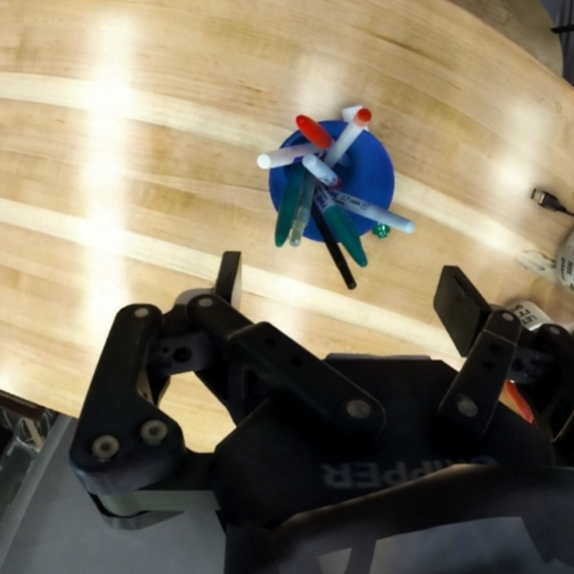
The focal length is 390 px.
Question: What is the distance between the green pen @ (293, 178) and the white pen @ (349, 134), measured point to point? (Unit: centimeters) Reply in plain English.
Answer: I get 6.5 cm.

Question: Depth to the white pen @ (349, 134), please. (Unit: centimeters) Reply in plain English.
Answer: It's about 20.4 cm away.

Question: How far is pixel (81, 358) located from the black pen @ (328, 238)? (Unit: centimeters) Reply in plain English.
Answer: That's roughly 33.1 cm.

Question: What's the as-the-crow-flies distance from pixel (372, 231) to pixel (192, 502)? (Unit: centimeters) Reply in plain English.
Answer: I get 30.5 cm.

